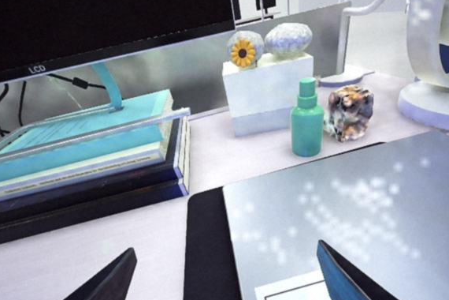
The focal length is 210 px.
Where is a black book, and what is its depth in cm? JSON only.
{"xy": [33, 208], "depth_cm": 28.0}
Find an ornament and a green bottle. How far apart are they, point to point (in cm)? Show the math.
Ornament: pixel (239, 43), depth: about 30.1 cm
Green bottle: pixel (311, 134), depth: about 29.6 cm
Difference across the image: about 16.8 cm
Depth difference = 30.1 - 29.6 = 0.5 cm
Straight-line distance = sqrt(difference across the image^2 + depth difference^2) = sqrt(16.8^2 + 0.5^2) = 16.8 cm
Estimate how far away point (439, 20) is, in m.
0.263
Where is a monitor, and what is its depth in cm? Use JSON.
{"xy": [47, 28], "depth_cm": 25.2}
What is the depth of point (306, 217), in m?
0.212
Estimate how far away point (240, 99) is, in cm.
36.6
